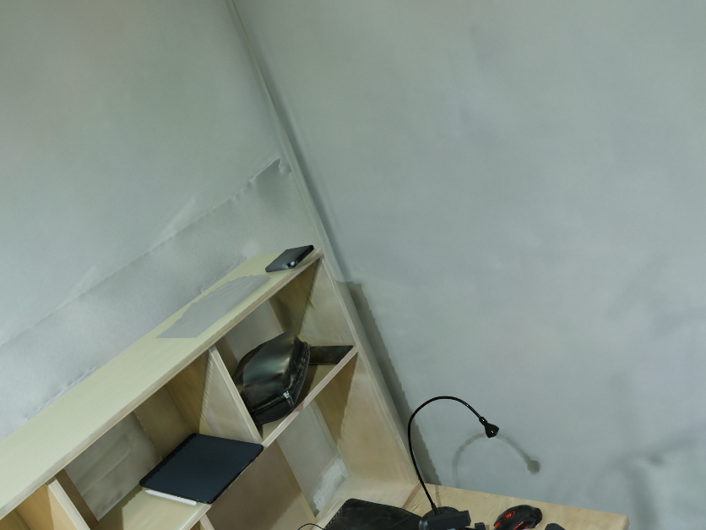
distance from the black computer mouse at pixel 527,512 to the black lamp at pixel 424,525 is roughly 0.3 m
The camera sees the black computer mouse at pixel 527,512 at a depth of 1.7 m.
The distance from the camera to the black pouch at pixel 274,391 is 1.5 m.
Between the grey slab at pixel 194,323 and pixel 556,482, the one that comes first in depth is the grey slab at pixel 194,323.
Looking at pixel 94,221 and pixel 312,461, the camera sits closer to pixel 94,221.
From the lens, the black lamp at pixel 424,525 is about 1.8 m away.
